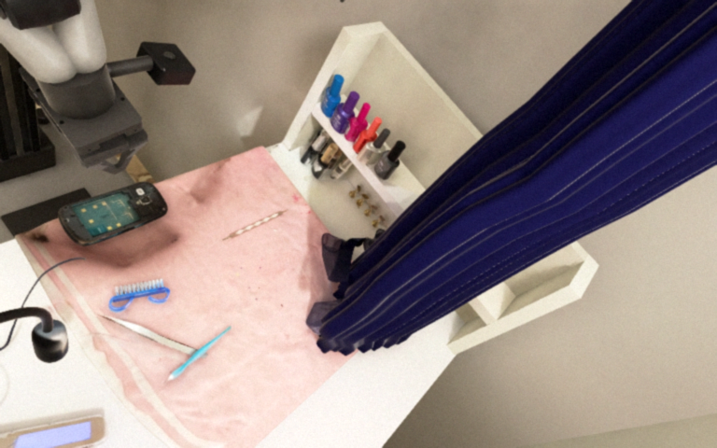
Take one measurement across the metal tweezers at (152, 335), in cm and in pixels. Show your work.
Actual size ≈ 11.8 cm
Edge pixels: (97, 313), (195, 353)
Size in the image = √((195 − 97)² + (353 − 313)²) = 106 px
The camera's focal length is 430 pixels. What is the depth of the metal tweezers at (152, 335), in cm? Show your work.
Distance = focal length × actual size ÷ size in the image = 430 × 11.8 ÷ 106 = 47.9 cm
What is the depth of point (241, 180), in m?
0.70
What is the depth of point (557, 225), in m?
0.37
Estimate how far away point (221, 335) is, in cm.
55.5
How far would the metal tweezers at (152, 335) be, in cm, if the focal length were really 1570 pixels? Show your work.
Distance = focal length × actual size ÷ size in the image = 1570 × 11.8 ÷ 106 = 174.8 cm
